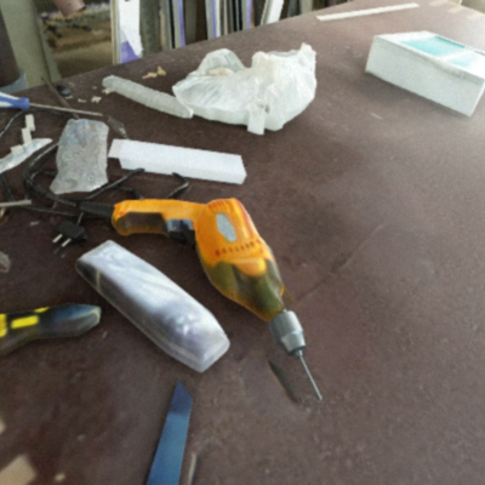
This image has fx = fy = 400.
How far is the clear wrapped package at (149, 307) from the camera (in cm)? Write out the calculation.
Physical size ≈ 7.4 cm
Edges: (135, 324), (173, 281)
Size in the image = sqrt((173 - 135)^2 + (324 - 281)^2) = 57 px
Depth = focal length * physical size / size in the image = 400 * 7.4 / 57 = 51.9 cm
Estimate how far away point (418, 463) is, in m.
0.463
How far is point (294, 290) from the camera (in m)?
0.607
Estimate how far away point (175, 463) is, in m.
0.417
